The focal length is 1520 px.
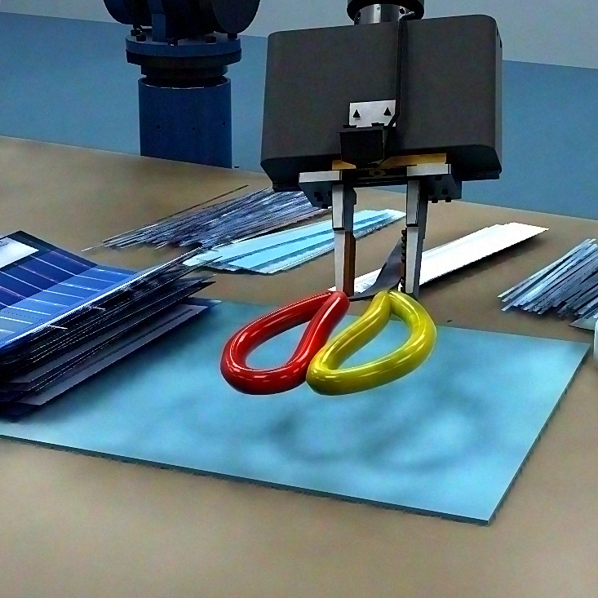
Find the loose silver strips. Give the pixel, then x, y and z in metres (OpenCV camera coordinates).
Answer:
[582, 288], at (0.189, -0.007, 1.013)

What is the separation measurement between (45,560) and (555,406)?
1.008ft

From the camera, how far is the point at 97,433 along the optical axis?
0.797m

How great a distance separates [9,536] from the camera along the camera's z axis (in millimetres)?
691

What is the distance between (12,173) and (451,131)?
0.628 meters

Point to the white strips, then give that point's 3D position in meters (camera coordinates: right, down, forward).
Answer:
(496,238), at (0.148, -0.045, 1.133)

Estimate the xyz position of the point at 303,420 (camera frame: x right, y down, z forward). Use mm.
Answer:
(2, 65, 813)

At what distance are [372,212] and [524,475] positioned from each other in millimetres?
491

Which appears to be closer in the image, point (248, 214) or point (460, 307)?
point (460, 307)

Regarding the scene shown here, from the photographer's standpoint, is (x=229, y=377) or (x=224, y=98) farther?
(x=224, y=98)

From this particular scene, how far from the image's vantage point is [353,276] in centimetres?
86.8

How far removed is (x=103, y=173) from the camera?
1376mm

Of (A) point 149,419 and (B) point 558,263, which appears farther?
(B) point 558,263

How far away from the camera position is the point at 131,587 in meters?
0.645

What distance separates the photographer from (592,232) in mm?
1182

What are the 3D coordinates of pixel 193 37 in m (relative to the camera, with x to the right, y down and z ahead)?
(-0.113, -0.281, 1.635)

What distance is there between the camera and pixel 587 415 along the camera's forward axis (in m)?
0.825

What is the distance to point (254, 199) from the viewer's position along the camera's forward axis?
1.252 m

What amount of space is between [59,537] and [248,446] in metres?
0.126
